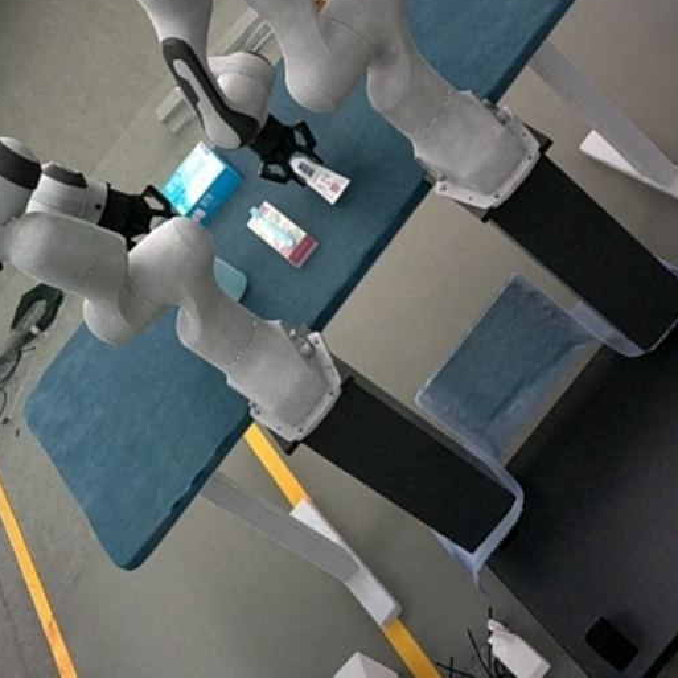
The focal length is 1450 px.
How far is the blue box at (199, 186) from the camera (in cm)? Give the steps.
Actual size ≈ 15.0 cm
Endpoints: (178, 212), (223, 158)
Size in the image = √((223 - 178)² + (212 - 158)²) = 70 px
Distance = focal length × actual size / size in the image = 1450 × 15.0 / 70 = 310.7 cm
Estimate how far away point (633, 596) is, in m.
2.612
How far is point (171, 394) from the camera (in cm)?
277.3
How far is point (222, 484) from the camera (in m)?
3.014
